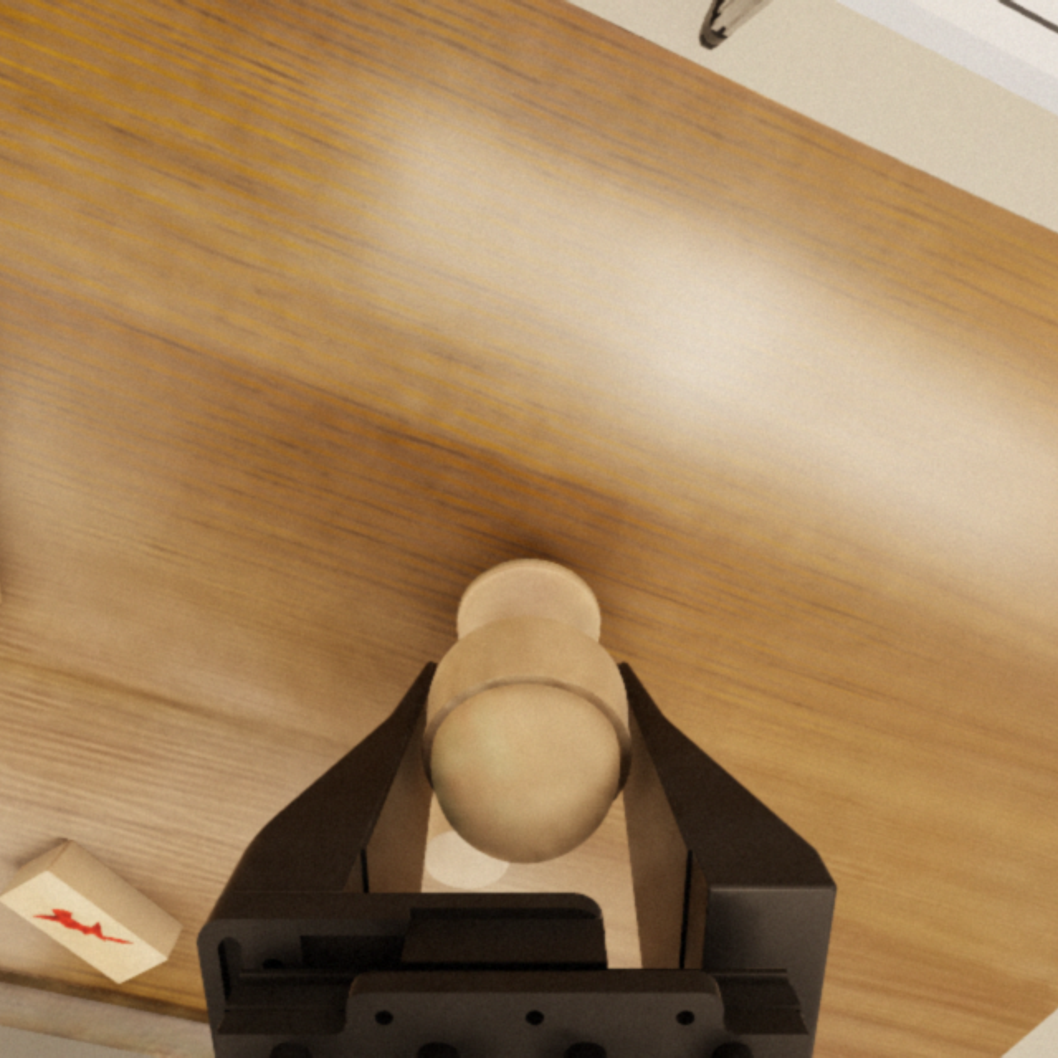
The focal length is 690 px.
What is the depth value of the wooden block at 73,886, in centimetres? 26.4 cm
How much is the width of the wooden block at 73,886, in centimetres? 3.4 cm
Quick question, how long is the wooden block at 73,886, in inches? 2.6 in
